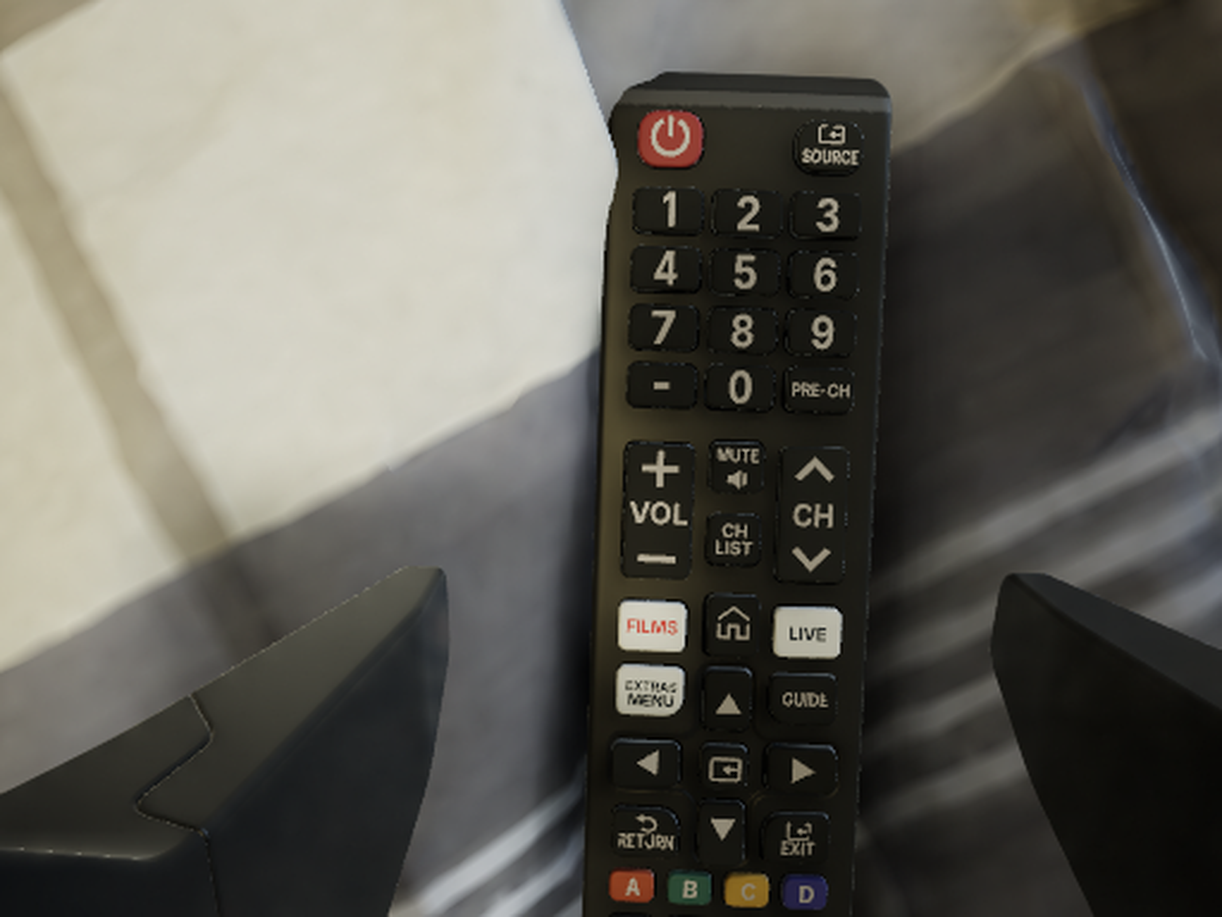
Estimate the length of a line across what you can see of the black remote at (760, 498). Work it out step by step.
Actual span ≈ 4.3 cm
Edges: (594, 491), (873, 503)
Span in pixels = sqrt((873 - 594)^2 + (503 - 491)^2) = 279 px
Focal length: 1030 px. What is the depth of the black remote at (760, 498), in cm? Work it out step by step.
Distance = focal length * actual span / span in pixels = 1030 * 4.3 / 279 = 15.9 cm
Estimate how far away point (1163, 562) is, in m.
0.153
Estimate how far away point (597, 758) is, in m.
0.160
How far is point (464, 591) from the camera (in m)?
0.155
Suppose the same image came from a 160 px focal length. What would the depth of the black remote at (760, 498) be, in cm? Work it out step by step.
Distance = focal length * actual span / span in pixels = 160 * 4.3 / 279 = 2.5 cm
